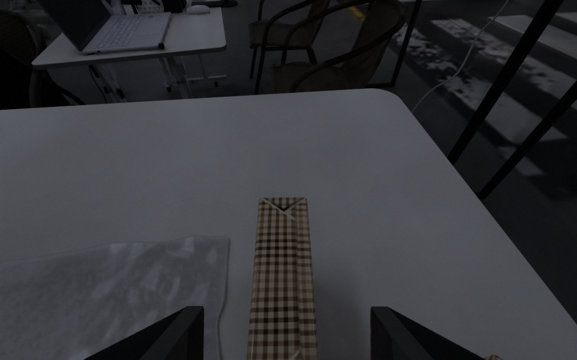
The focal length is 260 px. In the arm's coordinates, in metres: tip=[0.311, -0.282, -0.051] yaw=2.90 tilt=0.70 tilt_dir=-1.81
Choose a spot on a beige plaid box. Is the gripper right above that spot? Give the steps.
Beige plaid box: at (282, 269)
Going straight down, the gripper lands at: (287, 343)
Gap right in the image ~ -0.003 m
Gap up in the image ~ 0.032 m
Image right, in the arm's axes = (cos(yaw), sin(yaw)) = (cos(2.90), sin(2.90)) = (-0.971, 0.239)
Image up, in the arm's axes = (-sin(yaw), cos(yaw)) = (-0.239, -0.971)
Move = gap right * image right + gap up * image up = -0.003 * (-0.971, 0.239) + 0.032 * (-0.239, -0.971) = (-0.005, -0.032) m
New position = tip + move = (0.311, -0.282) + (-0.005, -0.032) = (0.306, -0.314) m
Length of the move = sqrt((-0.005)**2 + (-0.032)**2) = 0.032 m
Lined up (within 0.02 m)? 0.032 >= 0.02, so no
